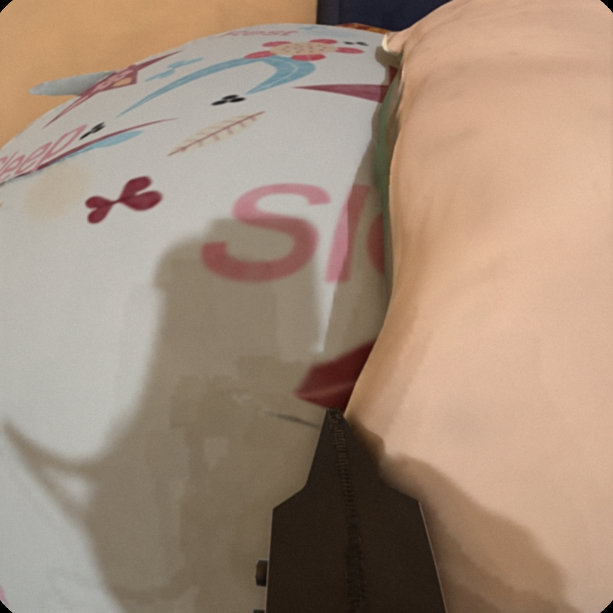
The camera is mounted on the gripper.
how far in front of the tool tip is point (457,131), along the approach
(in millimetres) Answer in JSON. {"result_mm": 28}
What's the distance between the gripper's fingertips and point (40,302) (millimetres)? Answer in JSON. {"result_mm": 174}
Report the depth value at point (51,269). (in millimetres) Answer in JSON. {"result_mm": 133}
Sideways and up-down adjustment to point the claw at point (51,269) (millimetres)? Answer in JSON. Positive means right and down. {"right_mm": -166, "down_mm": -25}
Give me the side offset to point (457,131), measured from the fingertips. (in millimetres) Answer in JSON. Count right as positive. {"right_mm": 41}
